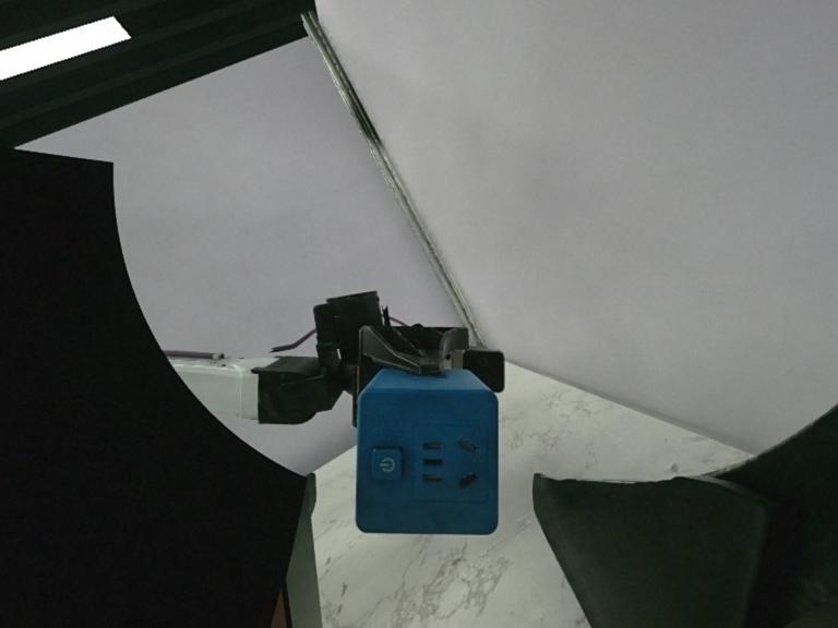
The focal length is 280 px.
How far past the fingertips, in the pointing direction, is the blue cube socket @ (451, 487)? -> 0.6 centimetres
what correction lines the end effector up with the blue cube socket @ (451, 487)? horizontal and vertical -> 1.2 centimetres to the right and 1.3 centimetres down
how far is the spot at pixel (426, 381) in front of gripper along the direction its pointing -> 3.4 centimetres
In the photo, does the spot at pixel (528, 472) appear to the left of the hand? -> no
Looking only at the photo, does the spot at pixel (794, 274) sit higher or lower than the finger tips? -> higher
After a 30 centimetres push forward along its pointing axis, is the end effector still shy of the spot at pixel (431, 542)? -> no
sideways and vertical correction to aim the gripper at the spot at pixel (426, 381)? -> 0.2 centimetres to the right and 2.1 centimetres up
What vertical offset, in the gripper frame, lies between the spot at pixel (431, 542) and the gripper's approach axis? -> 23.5 centimetres down
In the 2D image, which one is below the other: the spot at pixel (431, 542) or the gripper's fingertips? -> the spot at pixel (431, 542)
